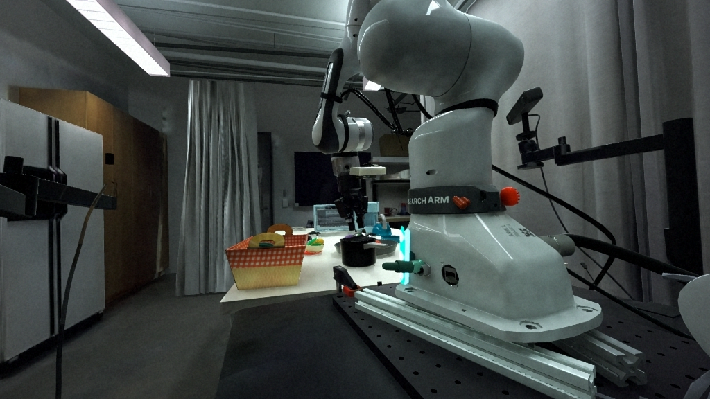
Could you estimate how far the surface at (224, 339) is from the camera? No need to be exact. 188 cm
Tell me the distance from the viewpoint to the black pot at (367, 257). No need to be exact. 77 cm
What's the camera's distance to the surface at (606, 391)? No need to be exact. 21 cm
Say which is nearer to the lens: the red checkered basket at (246, 273) or the surface at (394, 339). the surface at (394, 339)
Depth estimate for the surface at (214, 331), please. No need to be exact. 201 cm
Next: the surface at (606, 8) or the surface at (665, 384), which is closer to the camera? the surface at (665, 384)
What's the range from the camera to the surface at (371, 393)? No need to be exact. 23 cm
Any idea how far the red checkered basket at (246, 273) is from the black pot at (367, 257)? No need to be exact. 34 cm
